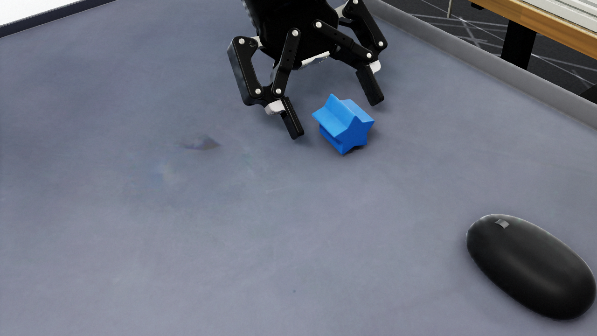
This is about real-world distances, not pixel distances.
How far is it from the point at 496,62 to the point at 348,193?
245 mm

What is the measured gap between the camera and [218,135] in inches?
22.87

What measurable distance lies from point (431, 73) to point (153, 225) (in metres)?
0.338

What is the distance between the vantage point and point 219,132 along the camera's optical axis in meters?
0.584

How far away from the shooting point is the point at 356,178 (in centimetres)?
53.2

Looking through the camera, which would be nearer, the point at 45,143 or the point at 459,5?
the point at 45,143

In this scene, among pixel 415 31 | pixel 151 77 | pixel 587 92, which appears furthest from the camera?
pixel 587 92

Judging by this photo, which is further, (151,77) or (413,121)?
(151,77)

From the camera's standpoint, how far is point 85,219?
50.4 centimetres

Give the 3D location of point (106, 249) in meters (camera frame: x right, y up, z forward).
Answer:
(-0.153, -0.065, 0.479)

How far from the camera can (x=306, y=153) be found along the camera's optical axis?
0.558 meters

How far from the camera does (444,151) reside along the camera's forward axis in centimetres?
55.5

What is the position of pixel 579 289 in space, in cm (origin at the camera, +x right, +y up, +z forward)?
(19.1, -8.3, 40.9)

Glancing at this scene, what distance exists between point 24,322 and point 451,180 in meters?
0.358

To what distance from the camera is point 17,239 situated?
1.607 ft

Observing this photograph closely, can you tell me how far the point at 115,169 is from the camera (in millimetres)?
549

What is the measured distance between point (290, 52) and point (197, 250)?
200 millimetres
